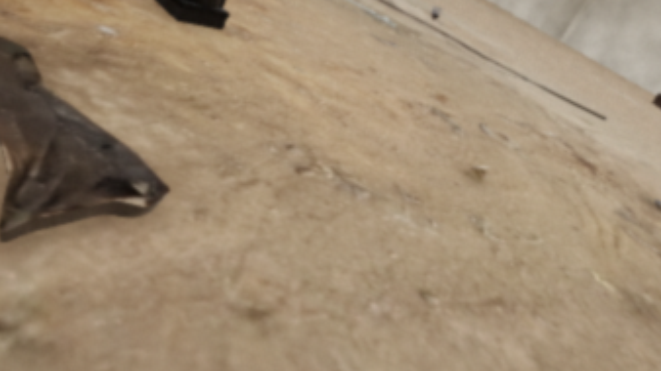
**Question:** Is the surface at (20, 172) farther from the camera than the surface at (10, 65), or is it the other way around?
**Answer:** the surface at (10, 65)

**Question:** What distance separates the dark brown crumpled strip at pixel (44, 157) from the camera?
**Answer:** about 27.8 centimetres

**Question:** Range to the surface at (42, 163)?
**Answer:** about 27.3 centimetres

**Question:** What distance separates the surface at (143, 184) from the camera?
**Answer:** about 28.6 centimetres

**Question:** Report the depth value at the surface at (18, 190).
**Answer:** about 25.0 centimetres

